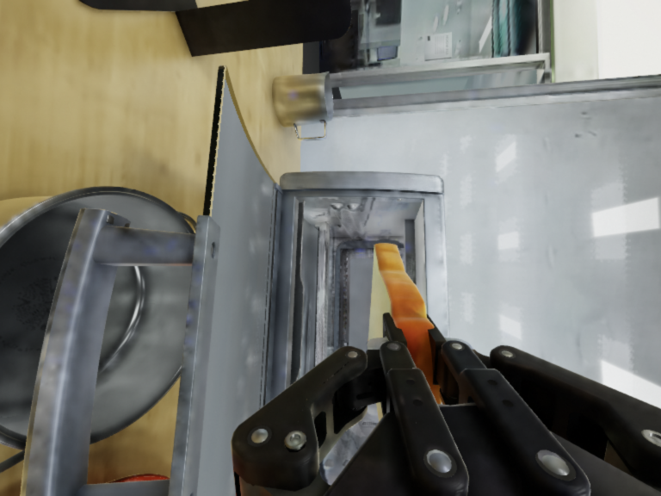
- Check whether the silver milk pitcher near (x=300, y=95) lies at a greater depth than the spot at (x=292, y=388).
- yes
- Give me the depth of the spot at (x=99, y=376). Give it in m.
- 0.179 metres
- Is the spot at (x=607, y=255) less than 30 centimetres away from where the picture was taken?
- no
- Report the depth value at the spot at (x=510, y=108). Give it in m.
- 0.687 metres
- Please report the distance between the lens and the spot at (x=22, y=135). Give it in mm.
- 149 millimetres
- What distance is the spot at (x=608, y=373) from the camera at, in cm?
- 61.7 centimetres
